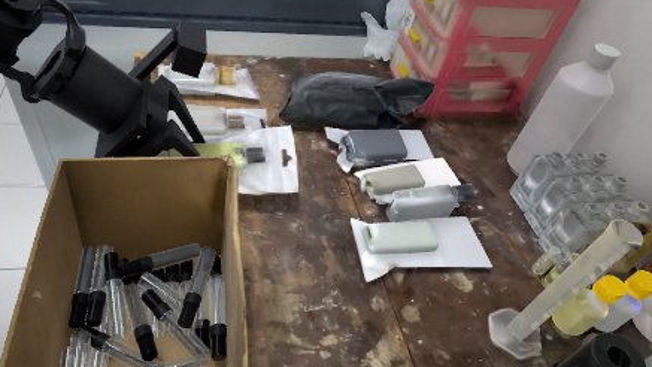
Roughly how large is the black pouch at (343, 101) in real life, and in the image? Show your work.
Physical size ~ 17.0 cm
Edges: (287, 101), (424, 101)
Apparent size = 424 - 287 = 137 px
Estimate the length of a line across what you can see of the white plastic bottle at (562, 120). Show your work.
Physical size ~ 5.9 cm
Edges: (538, 103), (581, 135)
Apparent size = sqrt((581 - 538)**2 + (135 - 103)**2) = 54 px
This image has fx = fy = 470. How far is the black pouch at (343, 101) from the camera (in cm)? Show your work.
Distance from the camera = focal length * physical size / apparent size = 470 * 17.0 / 137 = 58.3 cm
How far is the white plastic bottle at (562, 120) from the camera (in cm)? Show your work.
Distance from the camera = focal length * physical size / apparent size = 470 * 5.9 / 54 = 51.4 cm
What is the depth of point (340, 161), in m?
0.553
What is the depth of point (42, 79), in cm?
38.0
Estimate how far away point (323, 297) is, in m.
0.439
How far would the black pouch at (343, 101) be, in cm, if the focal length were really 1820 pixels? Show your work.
Distance from the camera = focal length * physical size / apparent size = 1820 * 17.0 / 137 = 225.8 cm
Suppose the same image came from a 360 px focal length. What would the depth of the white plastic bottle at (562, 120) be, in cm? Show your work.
Distance from the camera = focal length * physical size / apparent size = 360 * 5.9 / 54 = 39.3 cm
